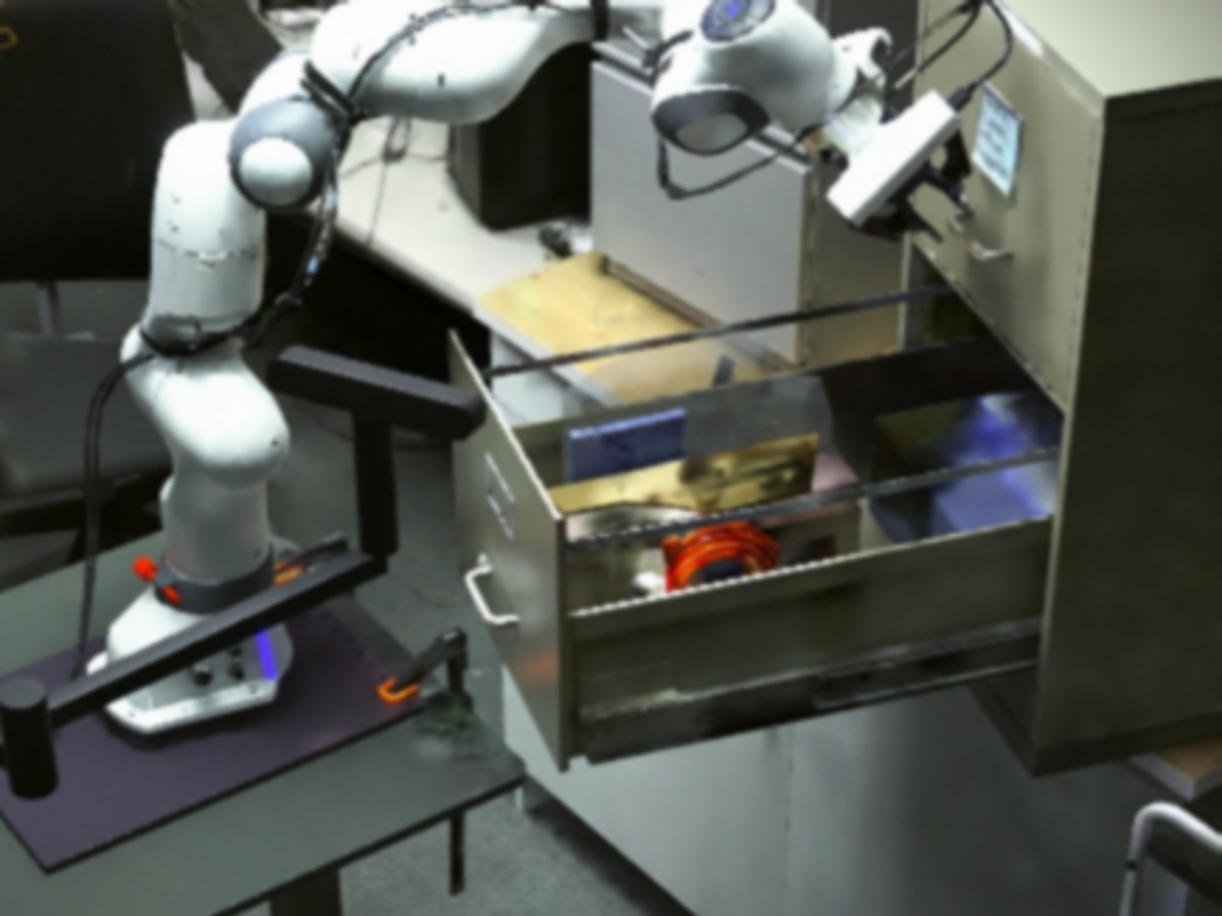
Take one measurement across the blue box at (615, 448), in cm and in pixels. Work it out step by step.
Real size ≈ 12.7 cm
Opposite edges: (567, 458), (685, 434)
Size in the image = sqrt((685 - 567)^2 + (458 - 434)^2) = 120 px
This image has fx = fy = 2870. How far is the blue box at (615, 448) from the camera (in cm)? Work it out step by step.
Distance = focal length * real size / size in the image = 2870 * 12.7 / 120 = 303.7 cm
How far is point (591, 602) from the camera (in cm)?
294.8
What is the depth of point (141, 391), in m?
2.930
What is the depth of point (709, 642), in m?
2.742
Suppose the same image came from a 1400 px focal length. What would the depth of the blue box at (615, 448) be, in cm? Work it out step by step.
Distance = focal length * real size / size in the image = 1400 * 12.7 / 120 = 148.2 cm
